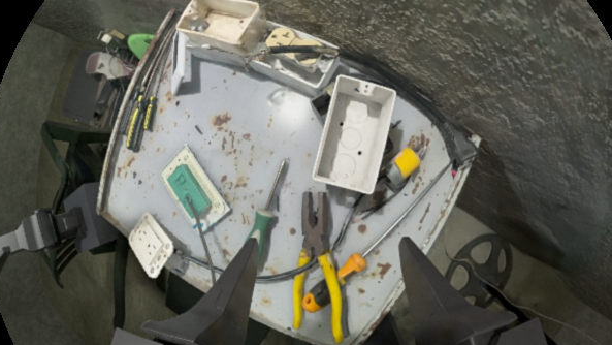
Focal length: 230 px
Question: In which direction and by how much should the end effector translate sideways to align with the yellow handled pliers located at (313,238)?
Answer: 12mm to the left.

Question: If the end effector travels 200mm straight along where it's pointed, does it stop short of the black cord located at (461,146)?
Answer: No.

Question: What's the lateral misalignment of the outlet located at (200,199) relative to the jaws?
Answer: 165mm to the left.

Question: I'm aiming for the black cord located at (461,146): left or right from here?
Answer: Right.

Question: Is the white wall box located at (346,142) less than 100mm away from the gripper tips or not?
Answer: No.

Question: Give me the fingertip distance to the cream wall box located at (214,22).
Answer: Approx. 314mm.

